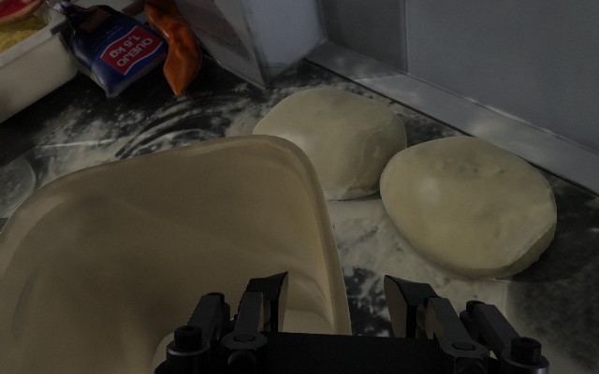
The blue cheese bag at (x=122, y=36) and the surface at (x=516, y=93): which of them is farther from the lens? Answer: The blue cheese bag at (x=122, y=36)
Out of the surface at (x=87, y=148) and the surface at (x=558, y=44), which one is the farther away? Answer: The surface at (x=87, y=148)
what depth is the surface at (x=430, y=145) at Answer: Approx. 0.537 m
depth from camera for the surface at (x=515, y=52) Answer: Approx. 0.542 m
